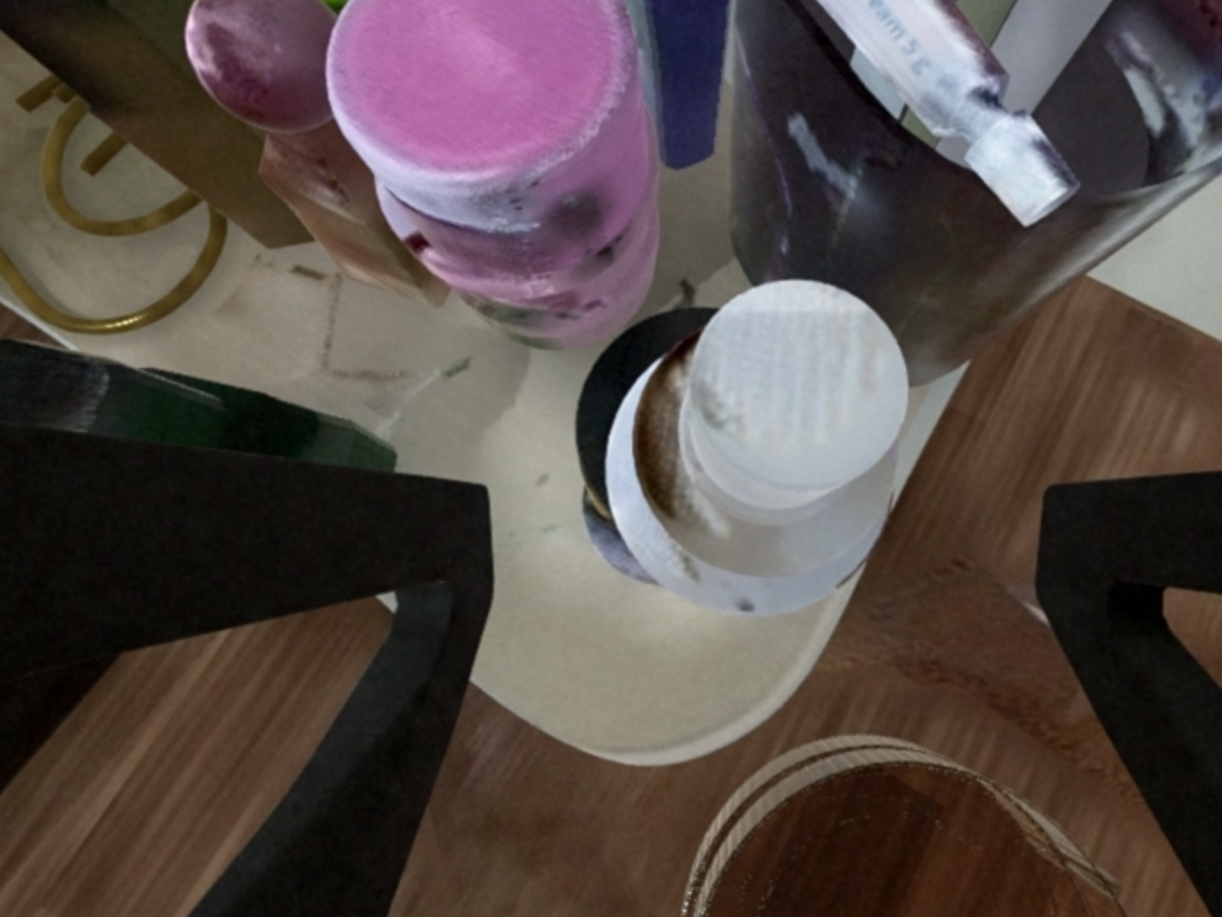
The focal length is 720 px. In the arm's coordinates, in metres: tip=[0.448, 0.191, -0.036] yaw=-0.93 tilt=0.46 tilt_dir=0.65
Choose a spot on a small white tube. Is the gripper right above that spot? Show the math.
Small white tube: pixel (887, 0)
Where the gripper would land: (759, 542)
Error right in the image ≈ 0.023 m
Error up in the image ≈ 0.085 m
Image right, in the arm's axes = (cos(yaw), sin(yaw)) = (cos(-0.93), sin(-0.93)) = (0.598, -0.802)
Image up, in the arm's axes = (-sin(yaw), cos(yaw)) = (0.802, 0.598)
Move = error right × image right + error up × image up = 0.023 × (0.598, -0.802) + 0.085 × (0.802, 0.598) = (0.082, 0.032) m
Goal = tip + move = (0.448, 0.191) + (0.082, 0.032) = (0.530, 0.223) m
Length of the move = √(0.082² + 0.032²) = 0.088 m
Lined up (within 0.02 m)? 0.088 ≥ 0.02, so no
